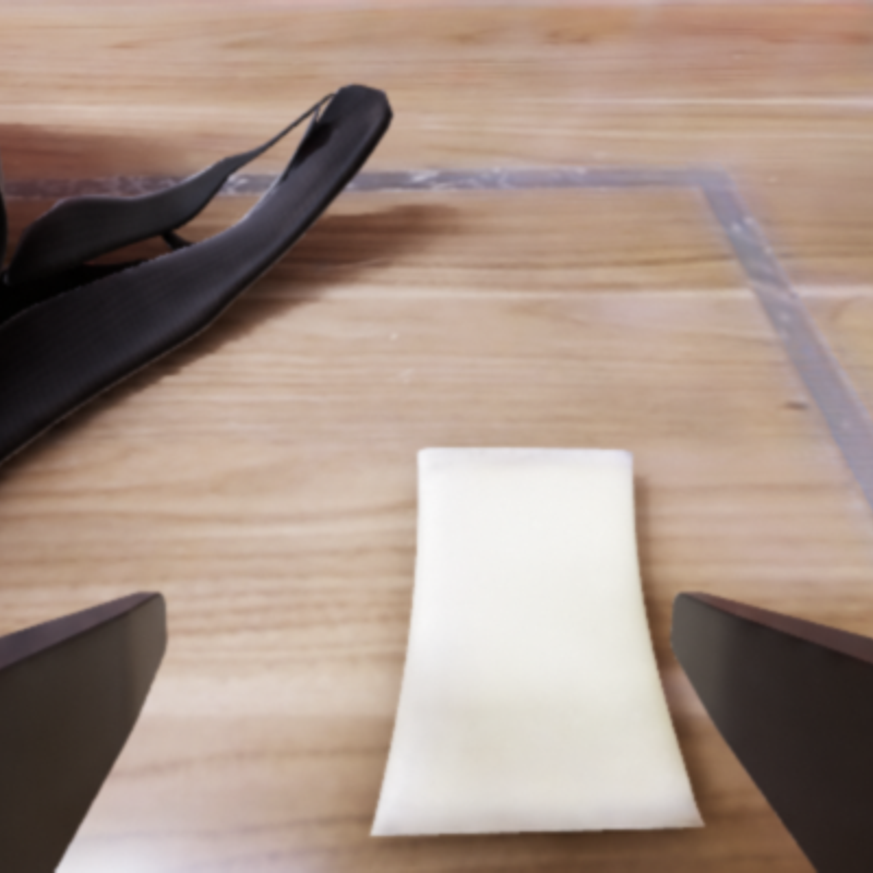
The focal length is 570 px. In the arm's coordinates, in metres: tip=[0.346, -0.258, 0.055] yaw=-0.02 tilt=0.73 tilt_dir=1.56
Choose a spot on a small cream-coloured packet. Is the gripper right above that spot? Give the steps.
Small cream-coloured packet: pixel (492, 727)
Where the gripper would land: (406, 691)
Offset right in the image ≈ 0.021 m
Offset up in the image ≈ -0.009 m
Image right, in the arm's axes = (cos(yaw), sin(yaw)) = (cos(-0.02), sin(-0.02)) = (1.000, -0.020)
Image up, in the arm's axes = (-sin(yaw), cos(yaw)) = (0.020, 1.000)
Move = offset right × image right + offset up × image up = 0.021 × (1.000, -0.020) + (-0.009) × (0.020, 1.000) = (0.021, -0.009) m
Goal = tip + move = (0.346, -0.258) + (0.021, -0.009) = (0.367, -0.267) m
Length of the move = √(0.021² + (-0.009)²) = 0.023 m
Lined up (within 0.02 m)? 0.023 ≥ 0.02, so no
